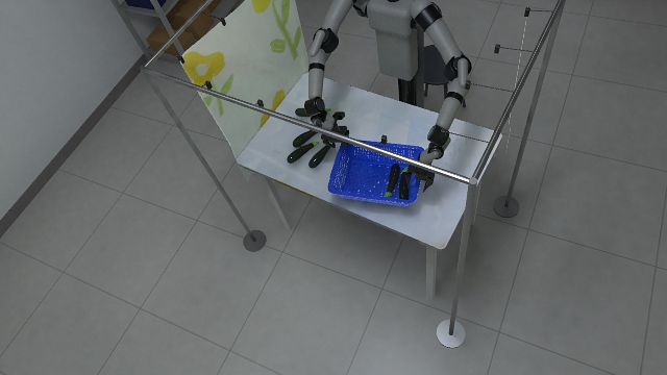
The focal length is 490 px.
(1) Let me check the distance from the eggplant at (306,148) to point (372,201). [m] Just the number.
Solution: 0.42
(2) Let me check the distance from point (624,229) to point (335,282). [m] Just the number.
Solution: 1.55
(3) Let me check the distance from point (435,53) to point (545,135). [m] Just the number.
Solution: 0.84
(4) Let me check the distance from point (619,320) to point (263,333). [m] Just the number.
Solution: 1.75
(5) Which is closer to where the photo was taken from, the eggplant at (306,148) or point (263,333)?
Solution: eggplant at (306,148)
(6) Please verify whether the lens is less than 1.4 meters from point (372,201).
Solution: no
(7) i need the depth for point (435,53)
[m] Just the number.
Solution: 2.84
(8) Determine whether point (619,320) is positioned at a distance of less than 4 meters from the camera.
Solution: yes
